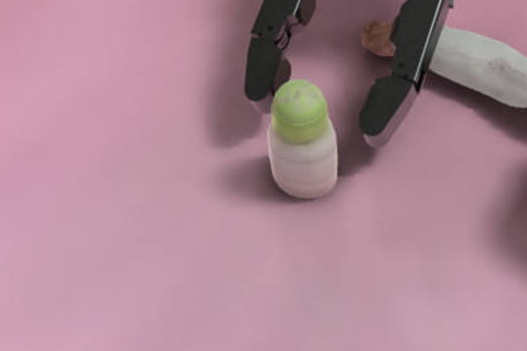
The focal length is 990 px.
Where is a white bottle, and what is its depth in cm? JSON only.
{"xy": [290, 163], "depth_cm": 75.1}
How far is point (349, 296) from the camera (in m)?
0.729
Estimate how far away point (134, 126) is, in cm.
83.7
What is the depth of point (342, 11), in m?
0.924
